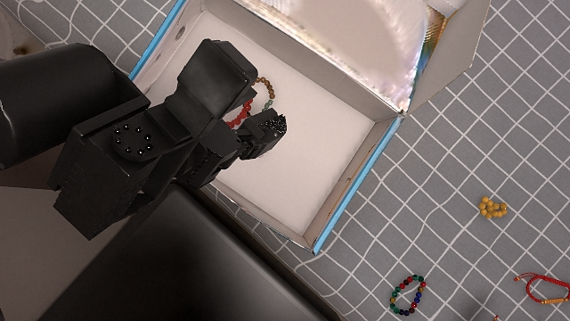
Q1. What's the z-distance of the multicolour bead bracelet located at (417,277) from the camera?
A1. 82.4 centimeters

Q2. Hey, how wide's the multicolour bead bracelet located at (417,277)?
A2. 4.6 centimeters

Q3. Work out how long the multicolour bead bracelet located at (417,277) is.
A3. 6.9 centimeters

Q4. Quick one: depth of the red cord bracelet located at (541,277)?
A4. 83.7 centimeters

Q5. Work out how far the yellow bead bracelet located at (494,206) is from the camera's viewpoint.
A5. 82.9 centimeters

